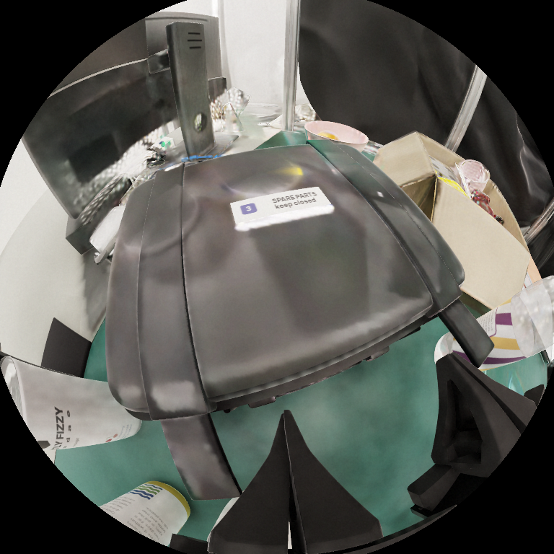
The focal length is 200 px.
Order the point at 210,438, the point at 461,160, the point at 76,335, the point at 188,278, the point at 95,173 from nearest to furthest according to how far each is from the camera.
the point at 210,438
the point at 188,278
the point at 76,335
the point at 95,173
the point at 461,160

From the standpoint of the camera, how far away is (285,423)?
2.92 inches

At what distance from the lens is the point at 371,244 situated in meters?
0.117

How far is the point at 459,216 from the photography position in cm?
17.9

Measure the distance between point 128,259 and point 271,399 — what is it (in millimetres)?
138

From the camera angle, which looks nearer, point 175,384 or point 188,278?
point 175,384

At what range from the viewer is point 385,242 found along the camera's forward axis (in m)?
0.118

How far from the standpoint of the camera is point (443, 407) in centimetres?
7.7

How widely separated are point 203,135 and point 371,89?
1.684ft

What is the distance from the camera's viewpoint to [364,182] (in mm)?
147

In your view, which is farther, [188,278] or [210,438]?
[188,278]

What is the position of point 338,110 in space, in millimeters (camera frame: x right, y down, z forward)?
(197, -534, 464)

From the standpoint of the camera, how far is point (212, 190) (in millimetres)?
140

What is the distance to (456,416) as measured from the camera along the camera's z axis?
0.071 meters

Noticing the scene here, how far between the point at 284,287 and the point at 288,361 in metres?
0.037

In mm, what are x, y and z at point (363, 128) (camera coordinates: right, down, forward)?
(276, -473, 472)

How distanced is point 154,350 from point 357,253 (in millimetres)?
123
